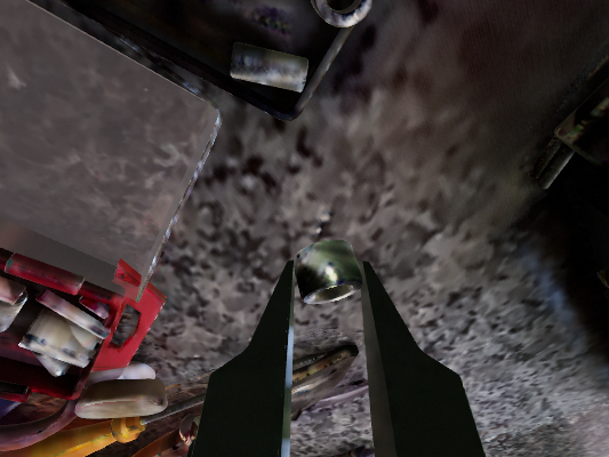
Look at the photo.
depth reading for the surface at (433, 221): 16 centimeters.
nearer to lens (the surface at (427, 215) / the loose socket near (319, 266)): The loose socket near (319, 266).
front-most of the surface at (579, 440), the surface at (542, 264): The surface at (542, 264).
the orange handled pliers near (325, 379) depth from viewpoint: 21 centimeters.
